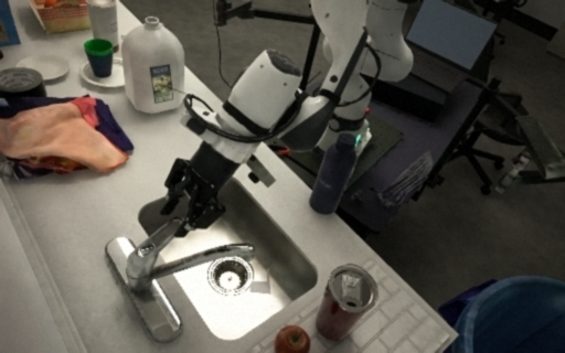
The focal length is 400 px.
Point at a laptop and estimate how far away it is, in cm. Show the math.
Position in the image: (439, 47)
Edges: (409, 27), (477, 61)
Size in the image = sqrt((477 - 409)^2 + (61 - 27)^2) = 76 px
Real size: about 33.7 cm
Depth = focal length * real size / size in the image = 400 * 33.7 / 76 = 177.4 cm
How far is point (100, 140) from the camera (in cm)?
97.7
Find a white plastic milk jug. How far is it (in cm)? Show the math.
Position in the image: (152, 61)
Edges: (152, 16), (152, 113)
Size in the image = 113 - 16 = 97 px
Real size: about 25.8 cm
Depth = focal length * real size / size in the image = 400 * 25.8 / 97 = 106.4 cm
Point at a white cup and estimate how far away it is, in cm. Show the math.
Position in the image: (103, 25)
Edges: (91, 28), (117, 27)
Size in the image = sqrt((117 - 91)^2 + (28 - 27)^2) = 26 px
Real size: about 7.8 cm
Depth = focal length * real size / size in the image = 400 * 7.8 / 26 = 120.0 cm
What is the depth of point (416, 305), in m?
0.858
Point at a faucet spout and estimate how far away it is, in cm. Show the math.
Position in the image: (214, 254)
Edges: (128, 280), (254, 250)
Size in the image = sqrt((254 - 128)^2 + (280 - 250)^2) = 130 px
Real size: about 24.0 cm
Depth = focal length * real size / size in the image = 400 * 24.0 / 130 = 73.8 cm
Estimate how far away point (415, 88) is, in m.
1.610
